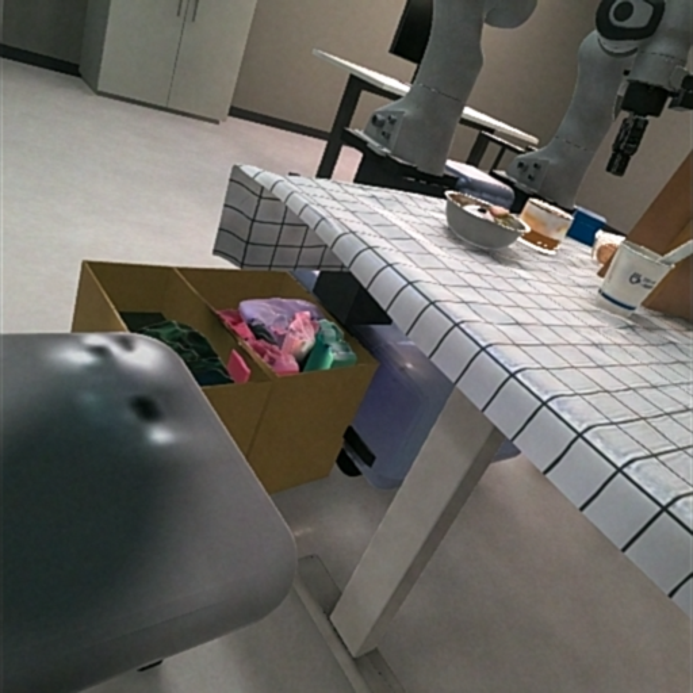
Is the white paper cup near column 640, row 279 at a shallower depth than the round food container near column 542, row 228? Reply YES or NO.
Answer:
YES
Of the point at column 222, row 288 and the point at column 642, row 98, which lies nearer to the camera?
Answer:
point at column 642, row 98
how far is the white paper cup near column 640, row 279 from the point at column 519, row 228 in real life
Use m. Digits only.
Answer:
0.186
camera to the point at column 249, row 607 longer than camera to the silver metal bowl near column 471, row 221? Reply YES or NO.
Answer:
NO
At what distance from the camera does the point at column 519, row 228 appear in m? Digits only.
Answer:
0.856
